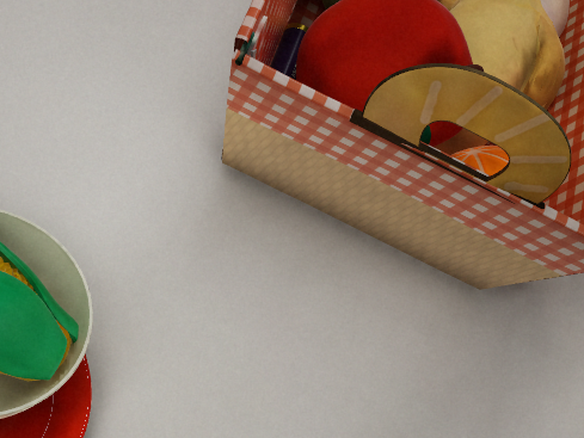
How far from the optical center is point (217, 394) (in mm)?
425

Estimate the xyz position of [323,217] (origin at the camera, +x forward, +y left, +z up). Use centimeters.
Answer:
(48.6, -1.4, 0.1)

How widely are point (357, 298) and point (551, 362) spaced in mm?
102

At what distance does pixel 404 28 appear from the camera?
444mm

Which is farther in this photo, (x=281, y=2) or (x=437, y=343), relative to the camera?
(x=437, y=343)

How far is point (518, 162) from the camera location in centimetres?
39.2

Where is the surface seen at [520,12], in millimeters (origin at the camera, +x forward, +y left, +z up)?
(515, -110, 100)

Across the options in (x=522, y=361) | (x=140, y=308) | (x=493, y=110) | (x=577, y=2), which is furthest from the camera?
(x=577, y=2)

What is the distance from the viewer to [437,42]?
445 millimetres

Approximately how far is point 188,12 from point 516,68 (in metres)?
0.159

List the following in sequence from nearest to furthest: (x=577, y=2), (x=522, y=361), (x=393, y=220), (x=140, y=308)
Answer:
1. (x=140, y=308)
2. (x=393, y=220)
3. (x=522, y=361)
4. (x=577, y=2)

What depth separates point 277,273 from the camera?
1.517 ft

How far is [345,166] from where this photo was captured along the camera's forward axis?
43.1 centimetres

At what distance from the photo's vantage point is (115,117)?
0.465m

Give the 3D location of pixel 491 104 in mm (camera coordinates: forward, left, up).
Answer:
(379, -71, 41)

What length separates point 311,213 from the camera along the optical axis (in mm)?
485

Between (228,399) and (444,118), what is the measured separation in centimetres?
14.1

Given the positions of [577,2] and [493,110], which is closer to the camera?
[493,110]

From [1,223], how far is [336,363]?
154 mm

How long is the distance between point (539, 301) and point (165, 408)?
0.201 metres

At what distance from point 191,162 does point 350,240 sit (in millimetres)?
81

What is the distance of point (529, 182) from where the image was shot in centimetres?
39.8
